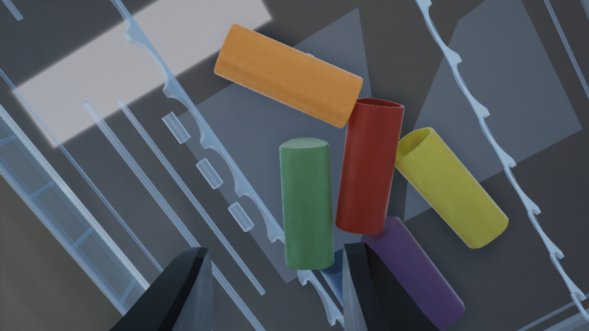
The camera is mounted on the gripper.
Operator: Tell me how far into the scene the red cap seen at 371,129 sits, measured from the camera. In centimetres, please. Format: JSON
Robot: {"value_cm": 10.9}
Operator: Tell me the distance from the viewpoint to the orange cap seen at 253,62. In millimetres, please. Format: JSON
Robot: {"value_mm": 104}
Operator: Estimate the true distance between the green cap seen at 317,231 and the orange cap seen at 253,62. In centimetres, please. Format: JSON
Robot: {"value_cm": 4.4}
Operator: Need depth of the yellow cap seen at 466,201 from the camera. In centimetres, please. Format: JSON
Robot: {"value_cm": 11.6}
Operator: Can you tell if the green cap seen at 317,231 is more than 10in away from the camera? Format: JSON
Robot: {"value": false}
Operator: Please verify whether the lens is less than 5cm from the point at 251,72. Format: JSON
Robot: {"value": false}
